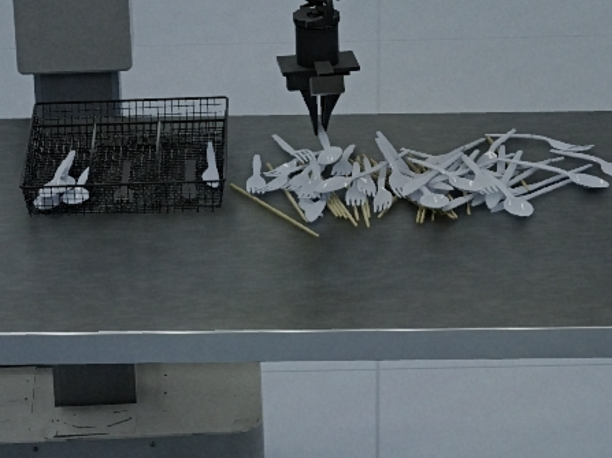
If I'm looking through this camera, how far away is the black wire cutlery basket seen at (189, 181)?
Relative to the camera, the black wire cutlery basket seen at (189, 181) sits at a depth of 4.38 metres.
Estimate how far from the lens the spot at pixel (349, 186) is.
The spot at pixel (349, 186) appears at a camera distance of 4.46 metres.
If I'm looking through this camera, how far away is the spot at pixel (604, 119)?
From the viewpoint of this photo, the spot at pixel (604, 119) is 4.69 metres away.
